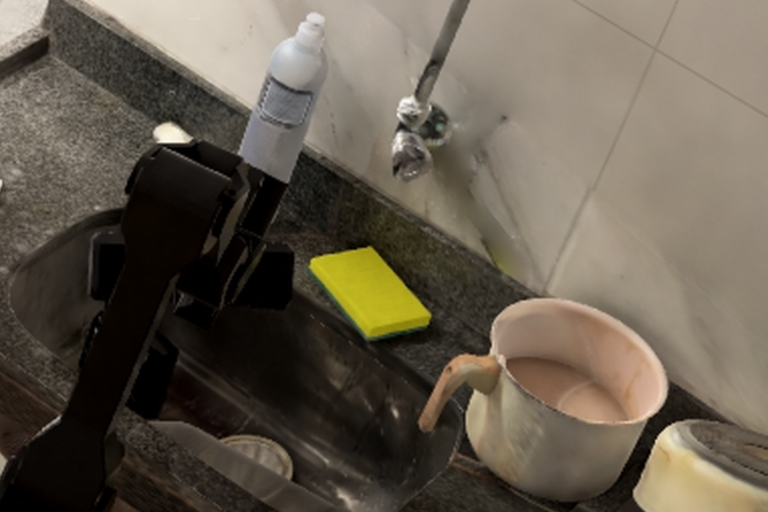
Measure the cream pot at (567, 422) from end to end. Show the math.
Actual size ≈ 15.7 cm
Endpoints: (487, 355), (634, 445)
Apparent size = √((634 - 487)² + (445 - 355)²) = 172 px
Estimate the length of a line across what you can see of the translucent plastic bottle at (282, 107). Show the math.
Actual size ≈ 5.6 cm
Endpoints: (256, 98), (312, 117)
Apparent size = √((312 - 256)² + (117 - 98)²) = 59 px
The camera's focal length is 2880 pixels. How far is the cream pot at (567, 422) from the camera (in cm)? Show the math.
Distance = focal length · actual size / apparent size = 2880 · 15.7 / 172 = 262.9 cm
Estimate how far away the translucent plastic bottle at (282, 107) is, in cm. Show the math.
Distance = focal length · actual size / apparent size = 2880 · 5.6 / 59 = 273.4 cm
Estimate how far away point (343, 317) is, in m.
2.765
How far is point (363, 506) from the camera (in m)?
2.803
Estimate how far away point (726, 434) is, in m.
2.591
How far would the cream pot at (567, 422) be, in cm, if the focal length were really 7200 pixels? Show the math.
Distance = focal length · actual size / apparent size = 7200 · 15.7 / 172 = 657.2 cm
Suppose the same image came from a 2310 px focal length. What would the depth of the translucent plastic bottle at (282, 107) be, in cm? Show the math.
Distance = focal length · actual size / apparent size = 2310 · 5.6 / 59 = 219.3 cm
